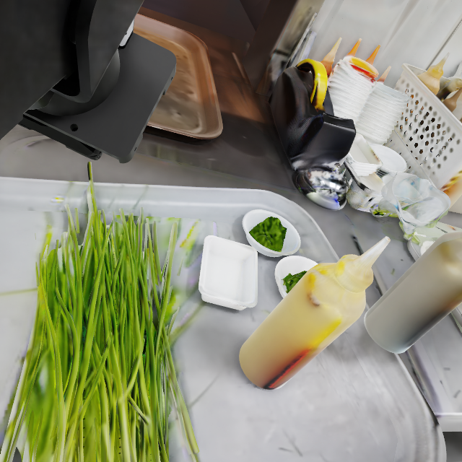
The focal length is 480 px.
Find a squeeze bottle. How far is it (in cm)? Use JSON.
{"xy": [408, 310], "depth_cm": 42.4}
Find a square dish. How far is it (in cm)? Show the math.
Location: (233, 277)
Opposite edges: (200, 269), (257, 276)
Size in the image = sqrt((257 - 200)^2 + (276 - 269)^2) = 57 px
Actual size: about 6.1 cm
Depth = focal length * actual size / size in the image = 480 * 6.1 / 57 = 51.4 cm
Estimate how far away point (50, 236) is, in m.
0.455
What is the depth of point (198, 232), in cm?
54.3
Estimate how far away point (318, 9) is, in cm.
78.0
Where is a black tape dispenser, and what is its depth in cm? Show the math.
Location: (309, 130)
Opposite edges: (278, 131), (333, 107)
Size in the image = sqrt((333 - 278)^2 + (131 - 107)^2) = 60 px
Actual size: about 9.4 cm
Depth = focal length * actual size / size in the image = 480 * 9.4 / 60 = 75.2 cm
